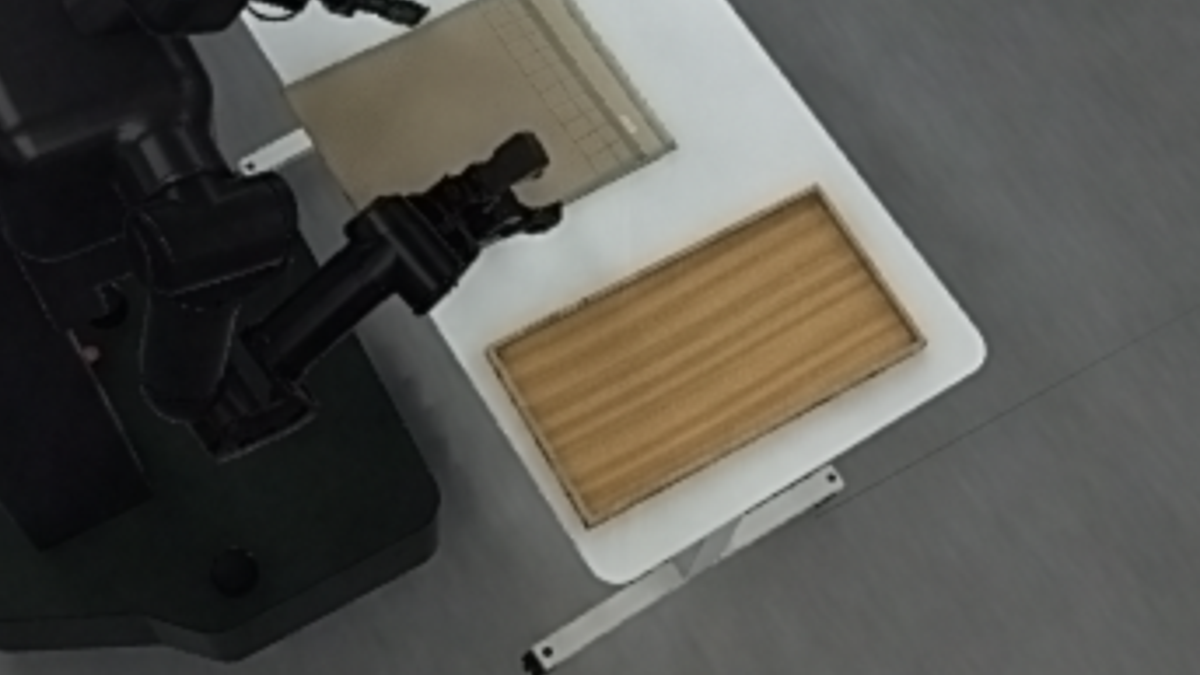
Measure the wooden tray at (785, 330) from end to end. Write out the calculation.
Real size ≈ 47.7 cm
Opposite edges: (542, 436), (860, 265)
Size in pixels = √((860 - 542)² + (436 - 265)²) = 361 px
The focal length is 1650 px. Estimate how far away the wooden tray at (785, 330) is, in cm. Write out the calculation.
Depth = focal length × real size / size in pixels = 1650 × 47.7 / 361 = 218.0 cm
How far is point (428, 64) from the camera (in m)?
2.227
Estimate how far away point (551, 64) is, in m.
2.244
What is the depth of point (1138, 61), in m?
3.343
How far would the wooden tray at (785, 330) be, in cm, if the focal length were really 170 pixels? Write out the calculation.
Depth = focal length × real size / size in pixels = 170 × 47.7 / 361 = 22.5 cm
